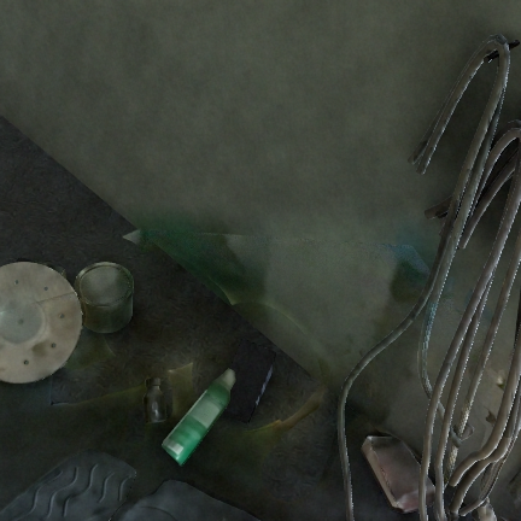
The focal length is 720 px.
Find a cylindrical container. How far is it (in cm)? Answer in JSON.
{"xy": [100, 302], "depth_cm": 85.3}
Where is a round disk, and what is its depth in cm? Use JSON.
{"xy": [28, 310], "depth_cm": 83.5}
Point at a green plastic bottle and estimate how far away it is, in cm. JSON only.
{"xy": [205, 405], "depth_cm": 77.5}
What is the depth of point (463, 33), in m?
0.516
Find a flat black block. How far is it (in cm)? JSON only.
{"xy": [252, 376], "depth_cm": 83.6}
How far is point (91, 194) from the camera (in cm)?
104.5
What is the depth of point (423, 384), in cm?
61.1
